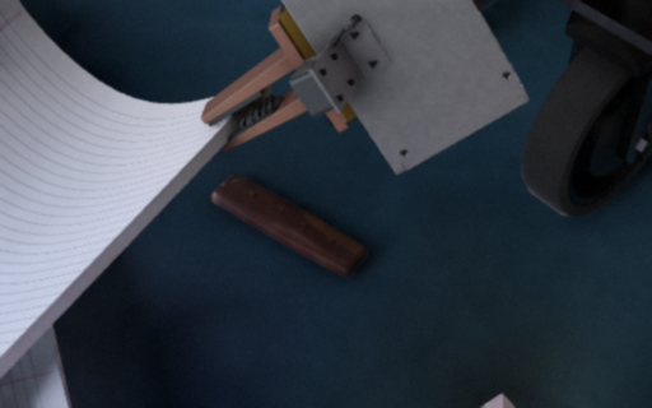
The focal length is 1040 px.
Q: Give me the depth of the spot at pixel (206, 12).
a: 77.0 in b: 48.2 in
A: b
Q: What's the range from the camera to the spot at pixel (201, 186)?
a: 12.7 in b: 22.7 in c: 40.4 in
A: c
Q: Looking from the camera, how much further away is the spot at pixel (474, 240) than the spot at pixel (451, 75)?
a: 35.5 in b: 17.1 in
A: b
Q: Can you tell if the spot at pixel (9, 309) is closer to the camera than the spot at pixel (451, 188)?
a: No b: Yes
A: b
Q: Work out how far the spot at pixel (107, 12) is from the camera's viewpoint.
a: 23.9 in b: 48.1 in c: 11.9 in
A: b
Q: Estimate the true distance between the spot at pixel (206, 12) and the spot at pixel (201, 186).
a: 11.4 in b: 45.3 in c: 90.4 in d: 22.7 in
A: a
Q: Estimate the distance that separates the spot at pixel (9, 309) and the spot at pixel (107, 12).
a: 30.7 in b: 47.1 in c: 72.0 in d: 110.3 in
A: a
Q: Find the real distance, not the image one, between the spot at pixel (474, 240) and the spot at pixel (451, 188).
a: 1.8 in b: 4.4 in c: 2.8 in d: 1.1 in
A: c
